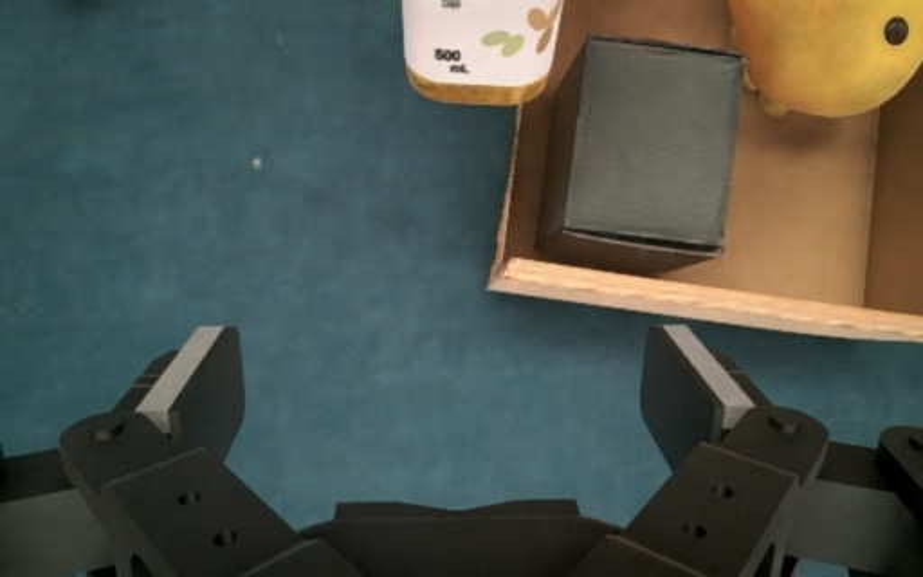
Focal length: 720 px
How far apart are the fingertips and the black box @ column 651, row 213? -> around 24.4cm
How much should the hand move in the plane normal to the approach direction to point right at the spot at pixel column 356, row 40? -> 5.0cm to the left, 5.9cm up
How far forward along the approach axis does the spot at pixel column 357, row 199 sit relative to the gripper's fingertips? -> around 31.5cm
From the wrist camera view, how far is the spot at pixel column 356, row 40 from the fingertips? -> around 36.7cm
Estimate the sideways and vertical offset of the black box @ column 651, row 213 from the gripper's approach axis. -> 11.2cm to the right, 2.3cm down
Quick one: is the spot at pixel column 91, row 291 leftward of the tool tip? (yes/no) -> yes
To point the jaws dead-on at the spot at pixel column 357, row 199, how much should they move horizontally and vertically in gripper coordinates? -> 4.9cm to the left, 3.7cm down
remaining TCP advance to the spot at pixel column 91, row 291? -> around 28.9cm
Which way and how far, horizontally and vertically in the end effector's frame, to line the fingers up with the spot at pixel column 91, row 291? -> 21.6cm to the left, 8.8cm down
